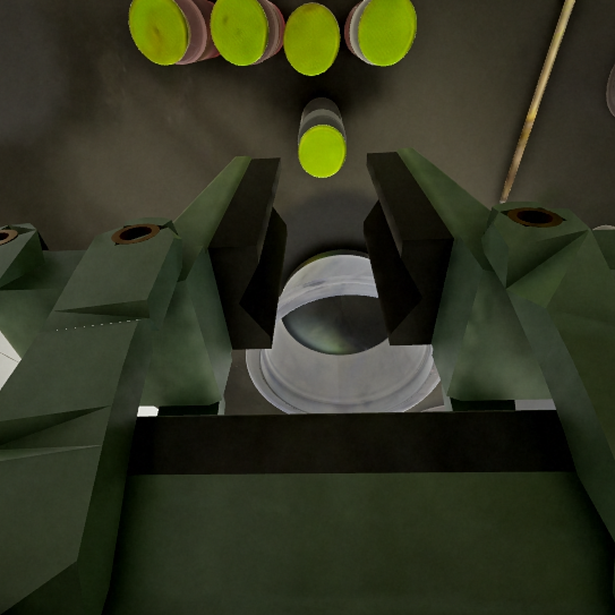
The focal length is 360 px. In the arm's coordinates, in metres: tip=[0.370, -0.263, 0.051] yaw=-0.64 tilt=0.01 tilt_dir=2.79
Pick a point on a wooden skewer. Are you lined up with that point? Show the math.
Wooden skewer: pixel (563, 24)
Where the gripper would land: (323, 162)
Error right in the picture ≈ 0.096 m
Error up in the picture ≈ 0.032 m
Picture right, in the arm's axes = (cos(yaw), sin(yaw)) = (cos(-0.64), sin(-0.64)) = (0.802, -0.597)
Picture up, in the arm's axes = (-sin(yaw), cos(yaw)) = (0.597, 0.802)
Move = error right × picture right + error up × picture up = 0.096 × (0.802, -0.597) + 0.032 × (0.597, 0.802) = (0.096, -0.032) m
Goal = tip + move = (0.370, -0.263) + (0.096, -0.032) = (0.466, -0.295) m
Length of the move = √(0.096² + (-0.032)²) = 0.101 m
Lined up (within 0.02 m)? 0.101 ≥ 0.02, so no
